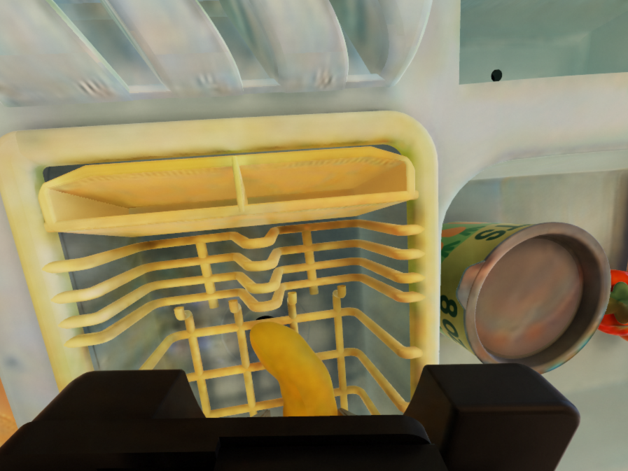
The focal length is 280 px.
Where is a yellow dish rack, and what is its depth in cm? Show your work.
Position in the image: (240, 199)
Opposite edges: (25, 279), (438, 260)
Apparent size = √((438 − 25)² + (279 − 260)²) = 413 px
Physical size ≈ 12.9 cm
Depth = focal length × physical size ÷ apparent size = 280 × 12.9 ÷ 413 = 8.7 cm
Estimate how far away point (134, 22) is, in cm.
6.5
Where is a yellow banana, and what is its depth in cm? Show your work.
Position in the image: (299, 362)
Opposite edges: (276, 378), (320, 359)
Apparent size = √((320 − 276)² + (378 − 359)²) = 48 px
Physical size ≈ 2.3 cm
Depth = focal length × physical size ÷ apparent size = 280 × 2.3 ÷ 48 = 13.4 cm
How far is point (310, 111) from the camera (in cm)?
9.0
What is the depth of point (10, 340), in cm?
9.2
